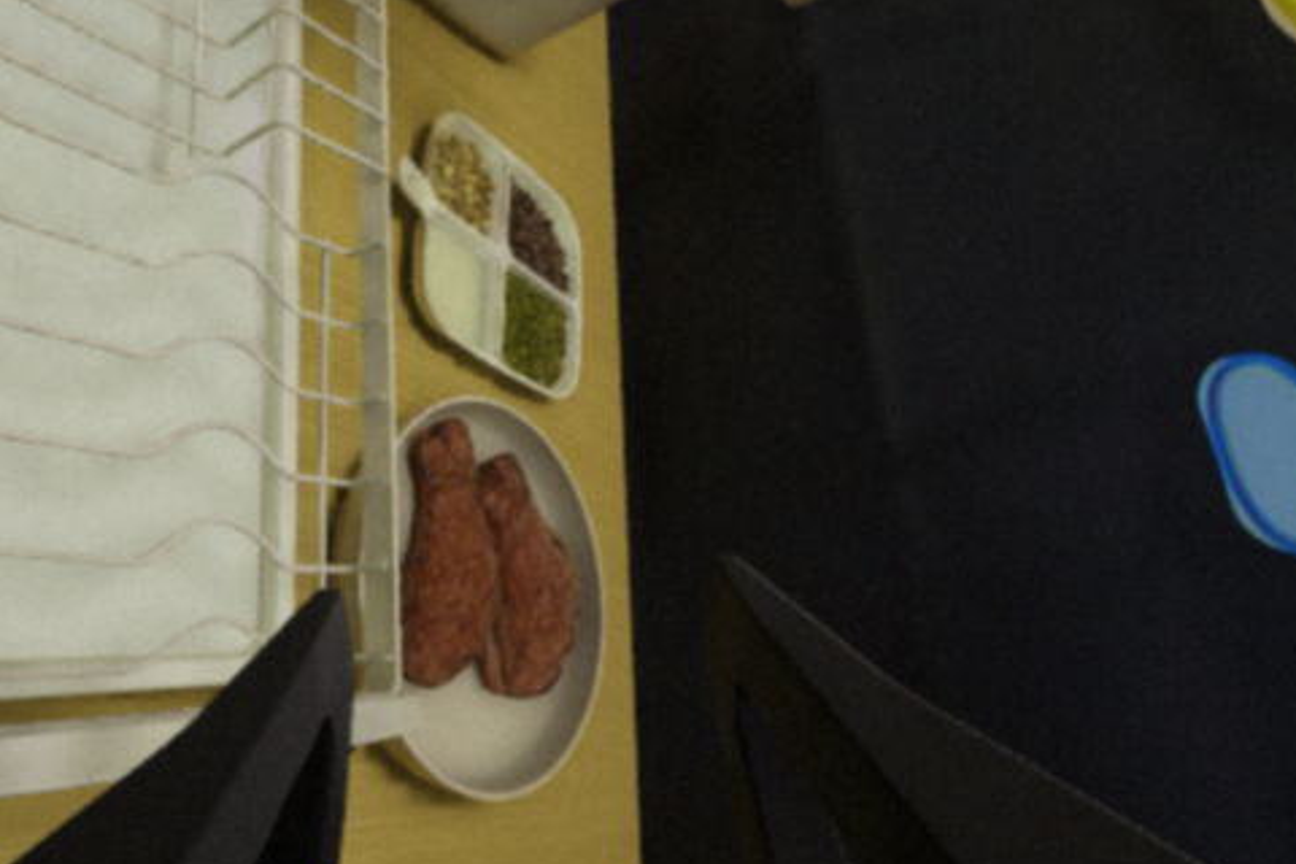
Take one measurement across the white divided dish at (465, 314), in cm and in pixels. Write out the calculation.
Actual size ≈ 17.2 cm
Opposite edges: (475, 124), (512, 377)
Size in pixels = √((512 − 475)² + (377 − 124)²) = 256 px
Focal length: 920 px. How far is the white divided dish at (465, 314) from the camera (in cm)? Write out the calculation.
Depth = focal length × actual size / size in pixels = 920 × 17.2 / 256 = 61.8 cm
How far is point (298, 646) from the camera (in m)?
0.095
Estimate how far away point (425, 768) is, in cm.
42.4
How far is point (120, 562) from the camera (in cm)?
29.7
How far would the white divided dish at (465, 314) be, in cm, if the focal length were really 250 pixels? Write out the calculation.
Depth = focal length × actual size / size in pixels = 250 × 17.2 / 256 = 16.8 cm
